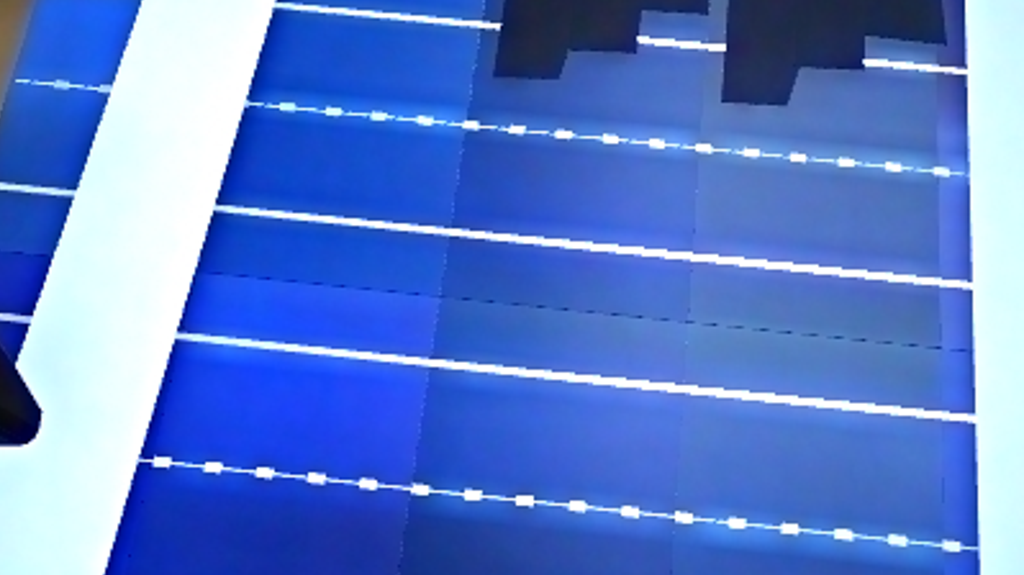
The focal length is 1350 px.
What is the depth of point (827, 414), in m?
0.179
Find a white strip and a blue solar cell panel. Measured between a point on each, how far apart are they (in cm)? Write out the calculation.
White strip: at (62, 501), depth ≈ 17.3 cm
Blue solar cell panel: at (676, 489), depth ≈ 17.5 cm
Offset in the image plane ≈ 7.9 cm
Depth offset = 17.5 - 17.3 = 0.2 cm
Distance = √(offset in the image plane² + depth offset²) = √(7.9² + 0.2²) = 7.9 cm
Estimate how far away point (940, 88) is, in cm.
20.0
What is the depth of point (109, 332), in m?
0.183
